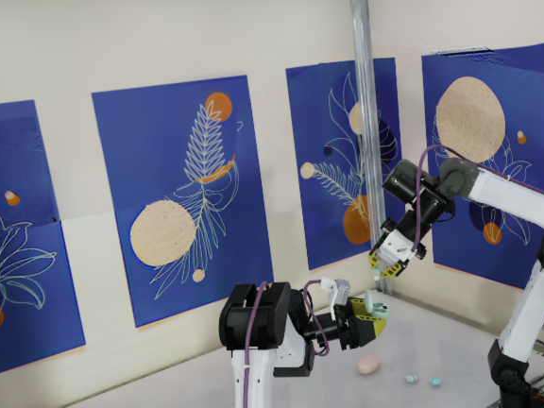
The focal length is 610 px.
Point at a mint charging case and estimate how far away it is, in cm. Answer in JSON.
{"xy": [378, 308], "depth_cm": 124.9}
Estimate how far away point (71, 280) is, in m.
1.471
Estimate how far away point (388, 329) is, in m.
1.714
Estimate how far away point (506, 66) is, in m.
1.469
